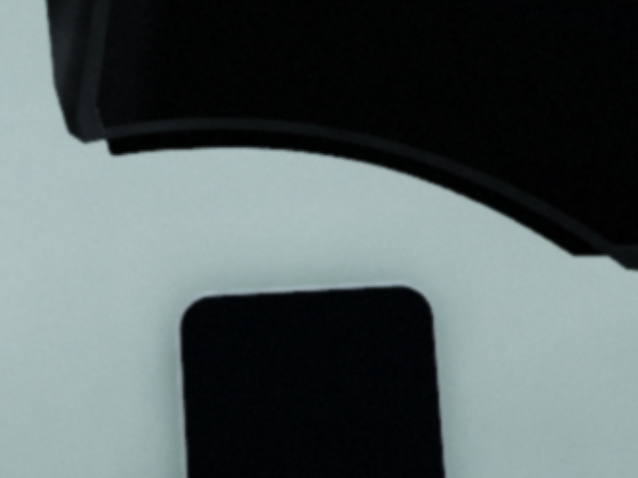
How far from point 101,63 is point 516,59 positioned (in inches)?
0.48

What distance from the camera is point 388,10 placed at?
0.82 inches

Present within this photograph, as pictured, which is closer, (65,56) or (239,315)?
(65,56)

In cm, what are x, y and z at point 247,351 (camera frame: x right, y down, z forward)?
(-2.0, 3.0, 16.5)

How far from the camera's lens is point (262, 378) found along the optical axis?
164 millimetres

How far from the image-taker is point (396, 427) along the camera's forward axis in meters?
0.168

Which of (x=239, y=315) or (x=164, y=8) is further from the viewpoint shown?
(x=239, y=315)

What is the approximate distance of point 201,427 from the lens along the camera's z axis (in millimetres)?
160

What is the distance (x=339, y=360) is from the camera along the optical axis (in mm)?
168

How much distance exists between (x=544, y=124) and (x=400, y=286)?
157 millimetres

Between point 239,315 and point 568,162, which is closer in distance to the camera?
point 568,162

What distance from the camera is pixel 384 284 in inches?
6.90

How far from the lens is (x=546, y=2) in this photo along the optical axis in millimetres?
22

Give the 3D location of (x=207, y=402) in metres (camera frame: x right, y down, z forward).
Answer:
(-0.030, 0.044, 0.161)

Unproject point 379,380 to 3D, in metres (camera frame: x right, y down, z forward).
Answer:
(0.015, 0.038, 0.169)

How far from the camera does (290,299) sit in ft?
0.555

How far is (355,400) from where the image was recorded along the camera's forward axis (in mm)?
167
